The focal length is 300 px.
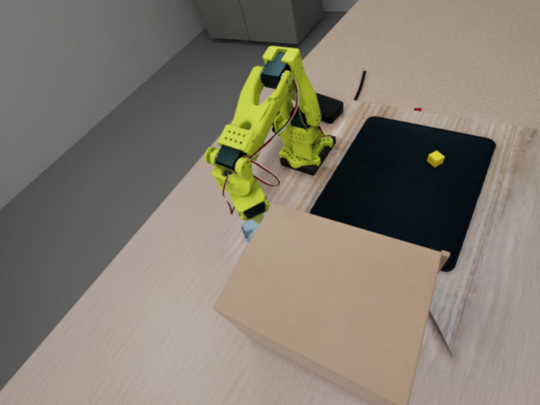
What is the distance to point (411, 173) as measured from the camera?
0.56 metres

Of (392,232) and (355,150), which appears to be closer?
(392,232)

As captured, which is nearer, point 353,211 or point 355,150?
point 353,211

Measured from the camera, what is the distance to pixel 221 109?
2080 millimetres

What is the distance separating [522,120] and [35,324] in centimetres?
195.8

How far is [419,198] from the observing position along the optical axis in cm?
52.3

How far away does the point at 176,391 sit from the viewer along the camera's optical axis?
434 millimetres

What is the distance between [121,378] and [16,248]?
5.869ft

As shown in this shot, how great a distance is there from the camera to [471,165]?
53.8 centimetres

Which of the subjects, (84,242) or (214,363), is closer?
(214,363)

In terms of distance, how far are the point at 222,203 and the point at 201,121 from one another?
62.57 inches

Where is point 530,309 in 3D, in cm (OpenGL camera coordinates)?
(33.9, -13.9, -40.0)

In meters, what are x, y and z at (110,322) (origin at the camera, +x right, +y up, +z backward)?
(-0.276, -0.208, -0.518)

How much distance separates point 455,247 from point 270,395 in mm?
344

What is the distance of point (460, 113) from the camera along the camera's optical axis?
675 mm

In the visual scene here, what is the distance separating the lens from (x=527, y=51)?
0.74 m

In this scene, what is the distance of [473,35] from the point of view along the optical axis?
82.4 cm
